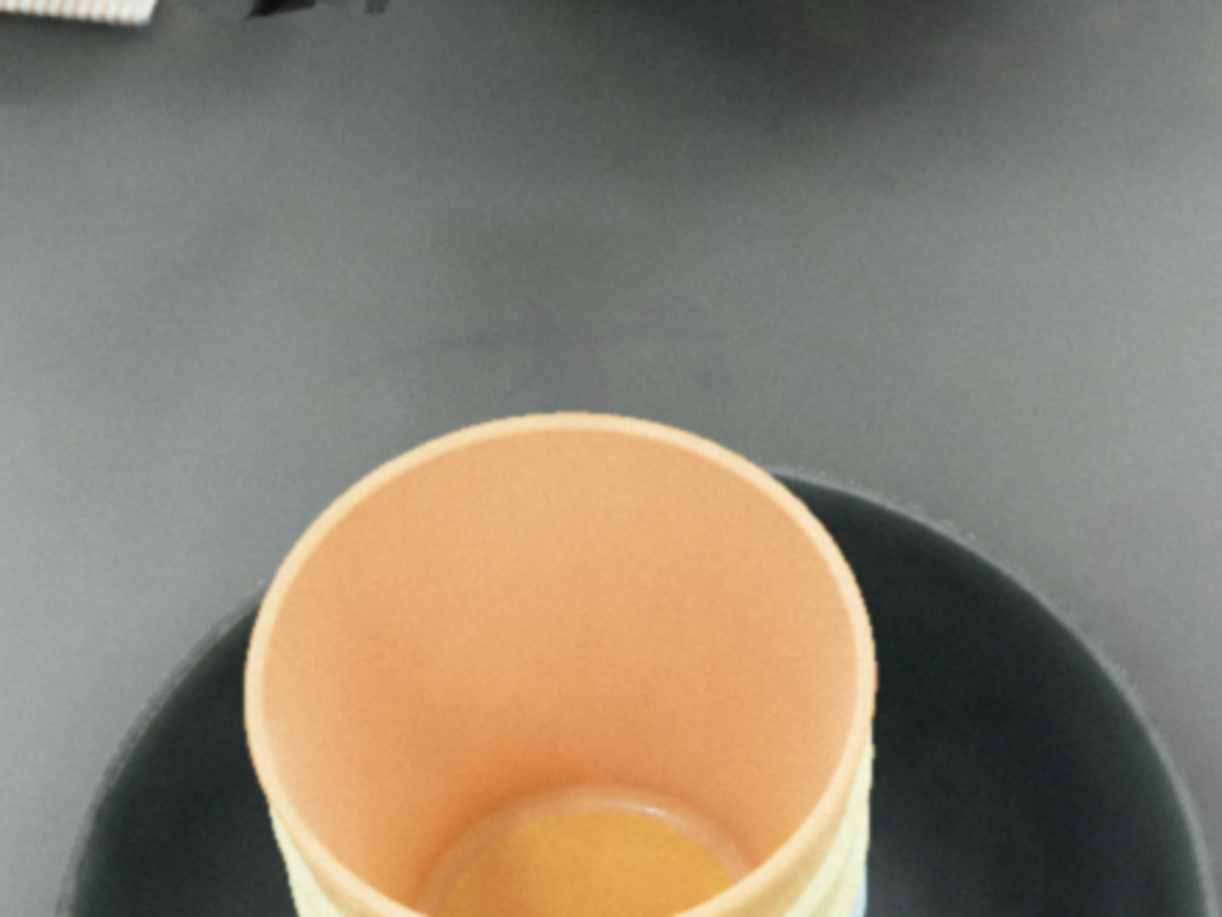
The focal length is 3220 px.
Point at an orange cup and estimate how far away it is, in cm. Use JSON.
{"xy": [606, 676], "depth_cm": 46.1}
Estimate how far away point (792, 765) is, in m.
0.444
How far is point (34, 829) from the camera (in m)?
0.556
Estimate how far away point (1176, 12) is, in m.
0.653
